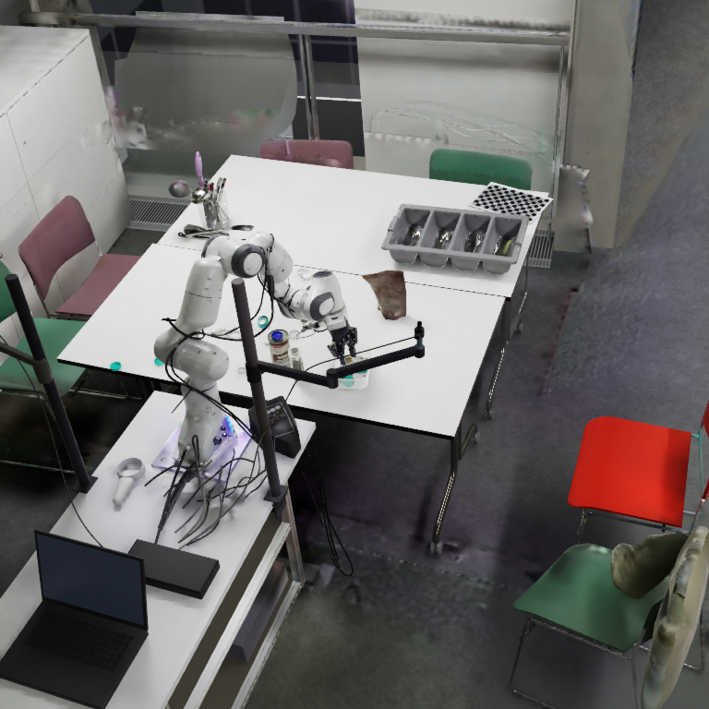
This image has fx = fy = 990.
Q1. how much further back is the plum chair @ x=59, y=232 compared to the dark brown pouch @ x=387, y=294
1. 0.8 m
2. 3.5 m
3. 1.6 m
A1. 1

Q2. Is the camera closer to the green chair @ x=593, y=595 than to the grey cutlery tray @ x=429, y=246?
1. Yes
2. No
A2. 1

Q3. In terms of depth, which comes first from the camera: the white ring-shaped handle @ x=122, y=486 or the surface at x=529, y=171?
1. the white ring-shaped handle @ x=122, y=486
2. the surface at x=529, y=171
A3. 1

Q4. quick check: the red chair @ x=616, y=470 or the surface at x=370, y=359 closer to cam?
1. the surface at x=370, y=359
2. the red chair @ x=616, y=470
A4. 1

